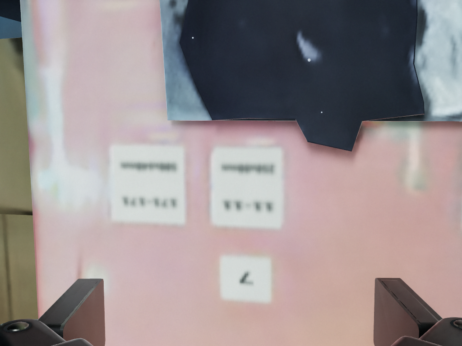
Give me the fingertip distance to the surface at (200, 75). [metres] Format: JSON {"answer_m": 0.132}
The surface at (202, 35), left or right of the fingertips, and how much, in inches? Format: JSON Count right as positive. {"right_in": -0.7}
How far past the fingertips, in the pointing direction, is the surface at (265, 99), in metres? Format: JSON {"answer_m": 0.094}
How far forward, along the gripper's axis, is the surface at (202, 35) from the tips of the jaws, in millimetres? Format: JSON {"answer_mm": 101}
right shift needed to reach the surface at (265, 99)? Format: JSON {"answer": true}
